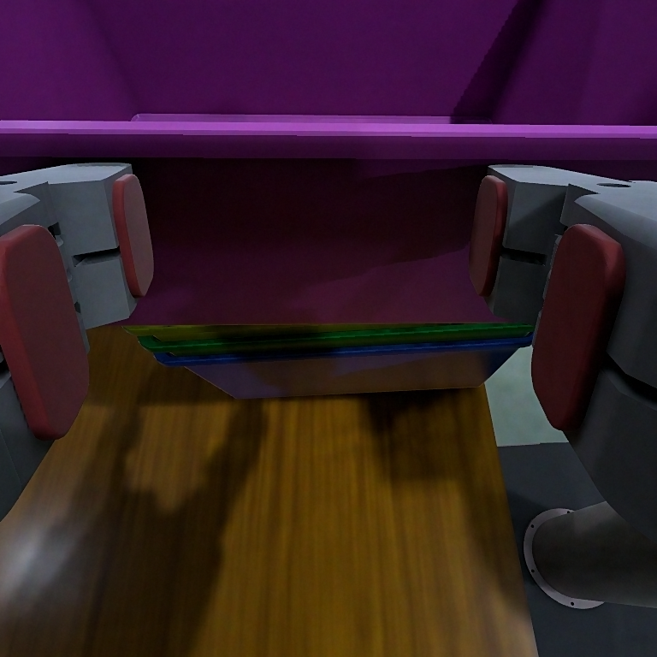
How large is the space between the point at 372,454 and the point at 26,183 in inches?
16.54

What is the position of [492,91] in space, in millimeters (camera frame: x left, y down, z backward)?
(-122, -176, -329)

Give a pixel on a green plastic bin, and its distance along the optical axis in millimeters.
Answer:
(321, 339), 342 millimeters

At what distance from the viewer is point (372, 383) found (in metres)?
0.458

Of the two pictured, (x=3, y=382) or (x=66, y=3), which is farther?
(x=66, y=3)

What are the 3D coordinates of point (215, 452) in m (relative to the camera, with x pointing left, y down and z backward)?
(0.121, 0.132, -0.474)

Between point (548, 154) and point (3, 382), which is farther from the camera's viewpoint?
point (548, 154)

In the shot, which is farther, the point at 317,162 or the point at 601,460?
the point at 317,162

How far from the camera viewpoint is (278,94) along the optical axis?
327 millimetres

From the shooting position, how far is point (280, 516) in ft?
1.436

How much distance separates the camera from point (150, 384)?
520mm

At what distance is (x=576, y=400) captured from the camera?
0.212 ft

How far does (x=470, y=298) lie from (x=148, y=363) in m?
0.426

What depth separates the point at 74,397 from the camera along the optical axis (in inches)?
2.89

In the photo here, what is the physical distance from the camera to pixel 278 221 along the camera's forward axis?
168mm

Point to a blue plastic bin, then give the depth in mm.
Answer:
[290, 381], 445 mm

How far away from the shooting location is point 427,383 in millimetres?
464

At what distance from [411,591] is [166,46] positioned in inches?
18.66

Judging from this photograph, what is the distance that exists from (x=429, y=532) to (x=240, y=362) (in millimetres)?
240
